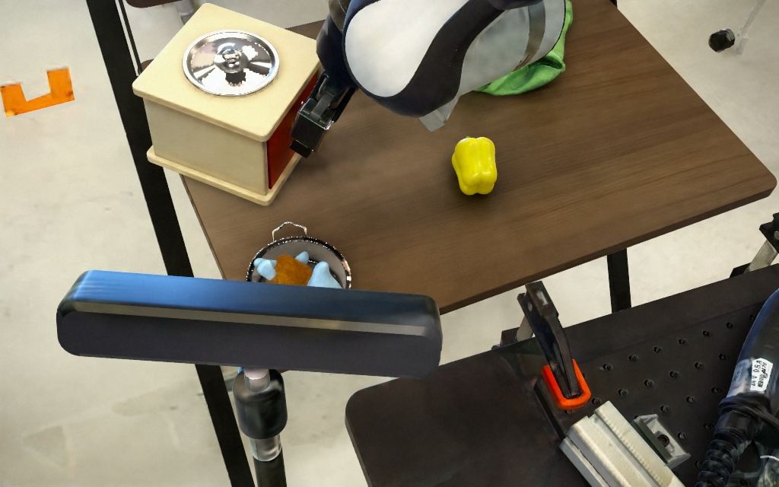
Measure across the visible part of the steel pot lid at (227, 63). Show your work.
Real span ≈ 9.7 cm
Edge pixels: (182, 63), (279, 63)
Span in the image = 279 − 182 = 97 px
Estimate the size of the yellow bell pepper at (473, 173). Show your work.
Real span ≈ 6.0 cm
Edge pixels: (472, 137), (475, 193)
Span in the image = √((475 − 472)² + (193 − 137)²) = 56 px
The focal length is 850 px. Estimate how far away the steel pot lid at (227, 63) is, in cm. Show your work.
Depth = focal length × real span / span in the image = 850 × 9.7 / 97 = 85.0 cm
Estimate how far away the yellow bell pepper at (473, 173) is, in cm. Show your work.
Depth = focal length × real span / span in the image = 850 × 6.0 / 56 = 91.1 cm
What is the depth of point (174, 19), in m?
2.146
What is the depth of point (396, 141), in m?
0.978
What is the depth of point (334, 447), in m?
1.487
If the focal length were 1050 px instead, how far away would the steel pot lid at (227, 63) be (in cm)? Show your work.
Depth = focal length × real span / span in the image = 1050 × 9.7 / 97 = 105.0 cm
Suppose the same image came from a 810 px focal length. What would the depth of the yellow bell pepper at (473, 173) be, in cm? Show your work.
Depth = focal length × real span / span in the image = 810 × 6.0 / 56 = 86.8 cm
